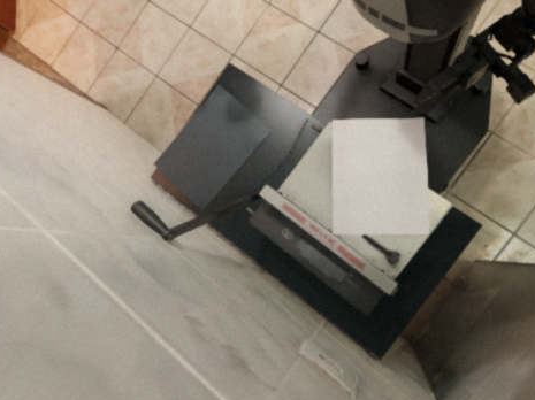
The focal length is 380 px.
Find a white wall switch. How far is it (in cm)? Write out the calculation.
Pixel: (313, 346)
Edge pixels: (303, 342), (355, 386)
Size in pixels = sqrt((355 - 303)**2 + (386 - 342)**2) = 68 px
Physical size ~ 11.7 cm
Depth = focal length * physical size / size in pixels = 380 * 11.7 / 68 = 65.4 cm
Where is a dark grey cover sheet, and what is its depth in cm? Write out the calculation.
Pixel: (192, 166)
Edge pixels: (177, 186), (245, 107)
Size in pixels = sqrt((245 - 177)**2 + (186 - 107)**2) = 104 px
Physical size ~ 30.0 cm
Depth = focal length * physical size / size in pixels = 380 * 30.0 / 104 = 109.6 cm
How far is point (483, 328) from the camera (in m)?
1.036
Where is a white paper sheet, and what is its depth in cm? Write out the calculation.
Pixel: (398, 176)
Edge pixels: (380, 118), (380, 234)
Size in pixels = 234 - 118 = 116 px
Physical size ~ 27.7 cm
Depth = focal length * physical size / size in pixels = 380 * 27.7 / 116 = 90.7 cm
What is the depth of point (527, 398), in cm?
66.1
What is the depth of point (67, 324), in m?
0.345
